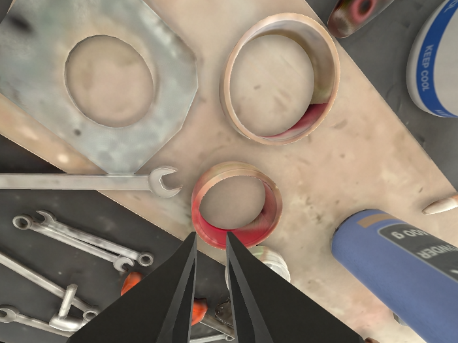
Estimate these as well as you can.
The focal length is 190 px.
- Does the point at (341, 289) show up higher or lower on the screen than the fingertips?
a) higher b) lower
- b
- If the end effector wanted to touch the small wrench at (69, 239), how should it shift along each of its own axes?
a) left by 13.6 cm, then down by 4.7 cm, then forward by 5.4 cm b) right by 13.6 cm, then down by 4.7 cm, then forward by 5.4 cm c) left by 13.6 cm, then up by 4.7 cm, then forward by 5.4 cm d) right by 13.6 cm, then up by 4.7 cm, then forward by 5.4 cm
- a
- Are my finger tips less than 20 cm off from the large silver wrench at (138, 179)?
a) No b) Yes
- b
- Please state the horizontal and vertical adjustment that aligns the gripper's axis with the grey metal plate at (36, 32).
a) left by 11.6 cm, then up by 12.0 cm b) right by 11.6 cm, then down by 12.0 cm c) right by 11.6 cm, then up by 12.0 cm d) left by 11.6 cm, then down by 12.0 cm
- a
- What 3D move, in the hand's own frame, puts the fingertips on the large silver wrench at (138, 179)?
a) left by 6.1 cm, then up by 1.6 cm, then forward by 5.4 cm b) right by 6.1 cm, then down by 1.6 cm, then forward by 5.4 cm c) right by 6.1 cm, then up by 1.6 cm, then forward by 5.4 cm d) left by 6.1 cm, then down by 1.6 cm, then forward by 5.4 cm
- a
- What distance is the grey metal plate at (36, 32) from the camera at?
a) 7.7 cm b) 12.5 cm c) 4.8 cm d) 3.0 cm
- b
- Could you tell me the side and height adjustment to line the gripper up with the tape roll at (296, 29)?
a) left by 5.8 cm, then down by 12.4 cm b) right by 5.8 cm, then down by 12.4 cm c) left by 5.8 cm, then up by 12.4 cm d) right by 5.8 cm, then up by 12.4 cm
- d
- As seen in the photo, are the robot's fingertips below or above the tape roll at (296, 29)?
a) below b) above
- a
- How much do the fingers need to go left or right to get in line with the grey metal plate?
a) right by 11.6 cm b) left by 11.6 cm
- b
